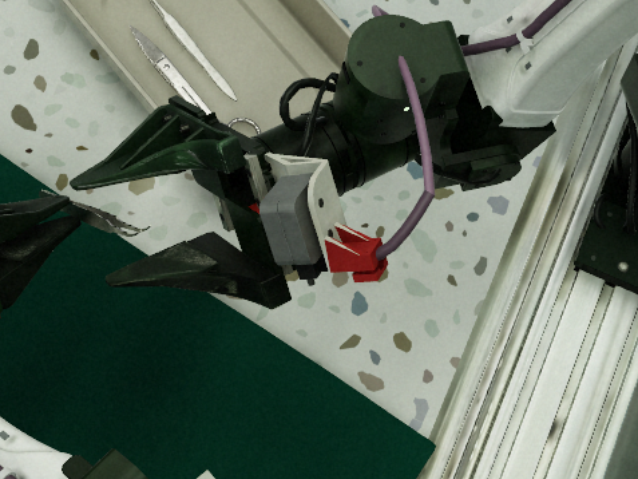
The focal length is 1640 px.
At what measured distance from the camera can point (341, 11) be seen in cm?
131.4

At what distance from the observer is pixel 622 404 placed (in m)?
1.21

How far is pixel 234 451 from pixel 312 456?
0.06 m

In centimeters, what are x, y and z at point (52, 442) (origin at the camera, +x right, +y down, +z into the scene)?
(-18.4, 14.0, 113.4)

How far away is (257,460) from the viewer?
1.15 metres

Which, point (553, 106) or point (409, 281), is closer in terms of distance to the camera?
point (553, 106)

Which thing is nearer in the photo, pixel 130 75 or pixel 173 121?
pixel 173 121

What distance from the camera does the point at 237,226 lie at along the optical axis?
1.01 meters

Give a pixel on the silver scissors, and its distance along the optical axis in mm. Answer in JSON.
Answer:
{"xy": [154, 59], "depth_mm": 1264}

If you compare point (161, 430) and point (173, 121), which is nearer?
point (173, 121)

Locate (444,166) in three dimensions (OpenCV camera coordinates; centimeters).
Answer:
(7.9, -4.6, 102.9)

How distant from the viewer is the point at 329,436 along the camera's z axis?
1.17 m

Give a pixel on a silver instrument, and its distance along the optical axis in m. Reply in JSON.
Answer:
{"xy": [82, 214], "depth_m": 1.005}

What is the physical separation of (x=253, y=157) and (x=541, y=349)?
1.178 ft

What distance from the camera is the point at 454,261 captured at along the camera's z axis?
123.9 cm

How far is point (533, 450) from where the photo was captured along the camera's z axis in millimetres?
1186

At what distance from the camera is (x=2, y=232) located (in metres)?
0.97

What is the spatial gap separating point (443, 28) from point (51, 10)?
16.45 inches

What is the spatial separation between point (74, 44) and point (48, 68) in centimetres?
2.9
